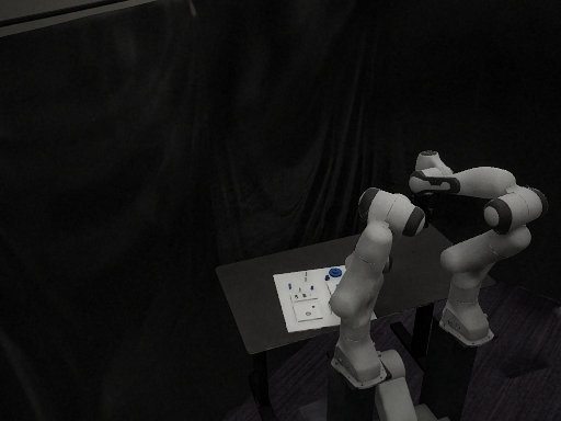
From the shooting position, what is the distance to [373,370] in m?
1.87

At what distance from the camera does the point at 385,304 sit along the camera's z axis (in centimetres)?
226.3

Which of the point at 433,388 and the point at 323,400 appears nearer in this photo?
the point at 433,388

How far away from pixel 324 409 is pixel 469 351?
76.9 centimetres

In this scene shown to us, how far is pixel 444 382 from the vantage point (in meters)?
2.23

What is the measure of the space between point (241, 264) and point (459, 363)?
108.7cm

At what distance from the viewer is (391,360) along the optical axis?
2290mm

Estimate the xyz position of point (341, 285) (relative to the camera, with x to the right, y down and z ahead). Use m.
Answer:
(0.207, 0.256, 1.750)

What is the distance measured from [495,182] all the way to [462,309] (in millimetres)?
592

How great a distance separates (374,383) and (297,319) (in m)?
0.44

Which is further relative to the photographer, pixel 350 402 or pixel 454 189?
pixel 350 402

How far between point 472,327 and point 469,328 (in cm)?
1.3

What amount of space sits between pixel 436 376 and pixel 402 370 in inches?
6.01

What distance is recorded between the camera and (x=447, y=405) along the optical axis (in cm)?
232.1

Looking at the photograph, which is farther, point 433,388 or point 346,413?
point 433,388

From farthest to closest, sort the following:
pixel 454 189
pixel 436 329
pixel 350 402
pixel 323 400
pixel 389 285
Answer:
pixel 323 400 → pixel 389 285 → pixel 436 329 → pixel 350 402 → pixel 454 189

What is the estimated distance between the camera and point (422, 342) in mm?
2859

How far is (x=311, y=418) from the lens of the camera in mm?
2466

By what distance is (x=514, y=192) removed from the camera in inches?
66.78

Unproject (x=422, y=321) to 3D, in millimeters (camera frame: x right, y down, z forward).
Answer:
(771, 604, 2788)

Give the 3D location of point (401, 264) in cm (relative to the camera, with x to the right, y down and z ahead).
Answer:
(59.0, 26.4, 250.0)

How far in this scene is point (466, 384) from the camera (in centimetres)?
229.6

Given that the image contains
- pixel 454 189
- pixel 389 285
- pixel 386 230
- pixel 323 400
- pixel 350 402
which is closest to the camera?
pixel 386 230
